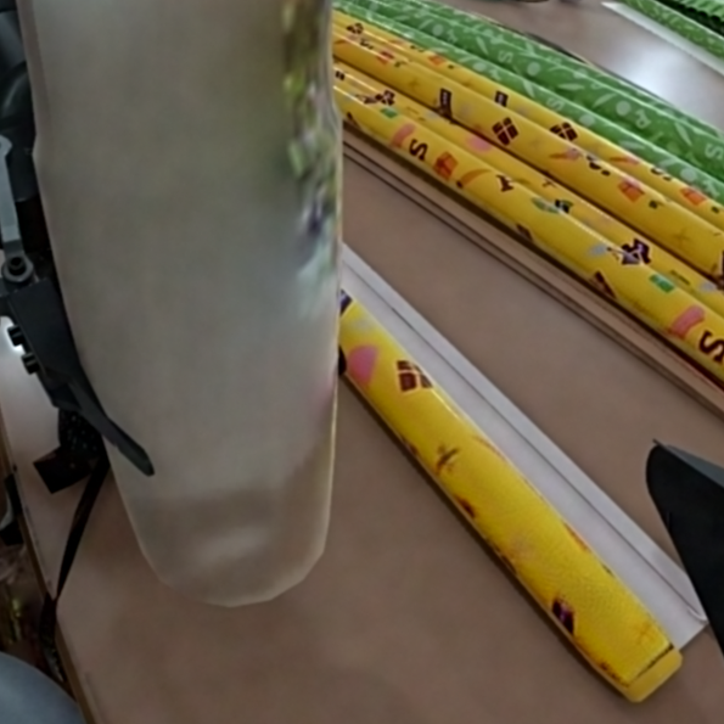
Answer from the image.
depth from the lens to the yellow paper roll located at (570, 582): 27.0 cm
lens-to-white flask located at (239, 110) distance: 11.6 cm
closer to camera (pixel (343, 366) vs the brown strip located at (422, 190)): pixel (343, 366)
